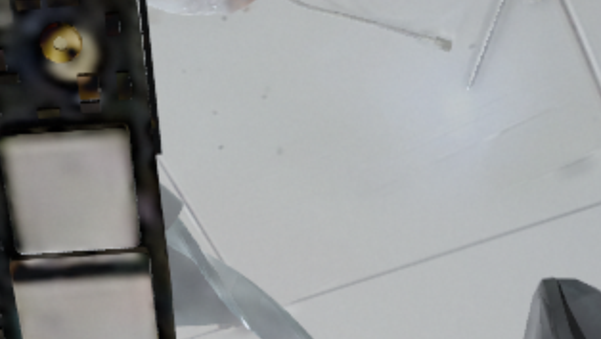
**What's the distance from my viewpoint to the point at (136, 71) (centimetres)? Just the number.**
12.5

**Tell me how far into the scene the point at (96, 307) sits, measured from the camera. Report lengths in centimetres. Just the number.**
13.7

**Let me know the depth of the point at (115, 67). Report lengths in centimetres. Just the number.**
12.5

